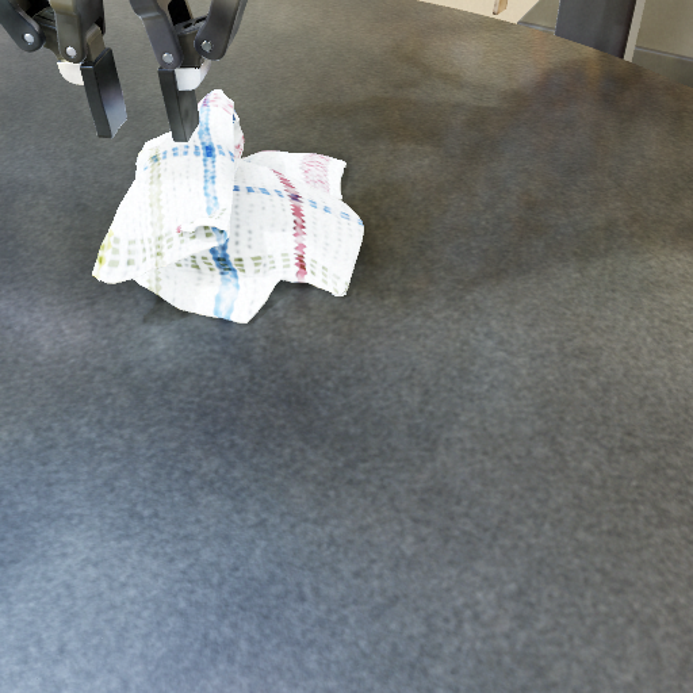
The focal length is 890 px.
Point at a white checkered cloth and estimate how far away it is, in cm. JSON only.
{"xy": [265, 221], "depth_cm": 46.1}
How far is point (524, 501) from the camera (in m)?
0.35
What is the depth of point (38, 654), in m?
0.30
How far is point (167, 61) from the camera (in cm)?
38.5
